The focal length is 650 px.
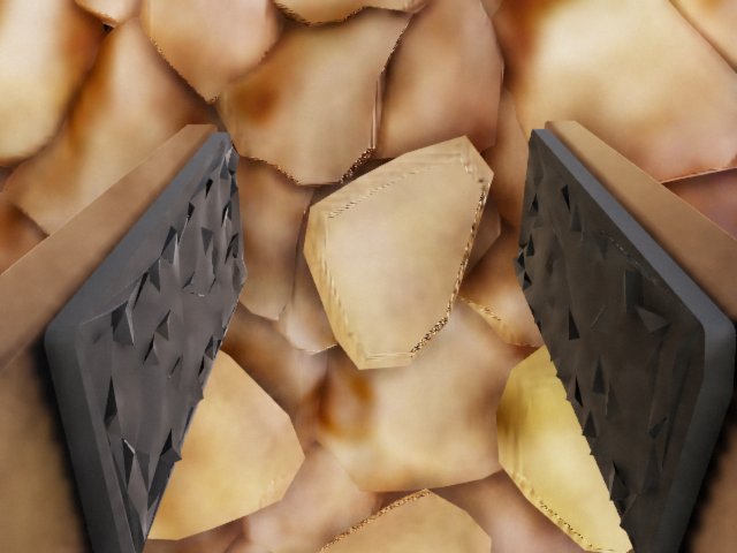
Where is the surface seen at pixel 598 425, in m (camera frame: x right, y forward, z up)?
(0.021, 0.060, -0.014)

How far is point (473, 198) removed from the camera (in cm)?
9.2

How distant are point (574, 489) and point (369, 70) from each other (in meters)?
0.070

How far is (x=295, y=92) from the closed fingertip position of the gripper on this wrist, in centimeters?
2.7

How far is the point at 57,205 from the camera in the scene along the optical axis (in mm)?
107

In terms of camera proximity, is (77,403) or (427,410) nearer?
(77,403)

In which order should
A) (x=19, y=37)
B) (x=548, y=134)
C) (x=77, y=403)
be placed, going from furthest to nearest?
1. (x=19, y=37)
2. (x=548, y=134)
3. (x=77, y=403)

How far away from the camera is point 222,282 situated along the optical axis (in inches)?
3.13

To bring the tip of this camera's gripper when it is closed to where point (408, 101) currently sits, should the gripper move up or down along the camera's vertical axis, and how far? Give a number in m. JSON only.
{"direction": "up", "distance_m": 0.019}

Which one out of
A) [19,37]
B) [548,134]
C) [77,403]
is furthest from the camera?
[19,37]

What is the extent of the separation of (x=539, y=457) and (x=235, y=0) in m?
0.083

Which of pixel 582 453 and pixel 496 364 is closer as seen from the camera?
pixel 582 453

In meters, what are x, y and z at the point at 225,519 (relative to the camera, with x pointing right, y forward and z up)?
(-0.022, 0.098, -0.036)

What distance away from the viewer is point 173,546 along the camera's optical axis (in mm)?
116

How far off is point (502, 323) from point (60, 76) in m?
0.083

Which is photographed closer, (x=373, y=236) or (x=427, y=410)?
(x=373, y=236)

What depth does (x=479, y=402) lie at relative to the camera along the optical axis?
11.3cm

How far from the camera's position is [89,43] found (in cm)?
10.9

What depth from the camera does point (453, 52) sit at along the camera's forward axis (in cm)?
10.5

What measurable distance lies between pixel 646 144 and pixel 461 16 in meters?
0.035

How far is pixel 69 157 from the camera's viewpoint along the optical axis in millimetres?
106

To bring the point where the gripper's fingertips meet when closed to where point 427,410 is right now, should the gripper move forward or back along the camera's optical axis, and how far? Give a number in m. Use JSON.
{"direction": "forward", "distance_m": 0.020}

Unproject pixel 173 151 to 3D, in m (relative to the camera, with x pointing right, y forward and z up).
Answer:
(-0.023, 0.076, 0.014)

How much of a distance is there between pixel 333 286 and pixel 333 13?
4.3 cm

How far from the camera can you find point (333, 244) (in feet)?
0.301

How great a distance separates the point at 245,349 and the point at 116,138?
4.0 centimetres

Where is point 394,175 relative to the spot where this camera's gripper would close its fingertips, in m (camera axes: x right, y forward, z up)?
(0.002, 0.002, 0.005)
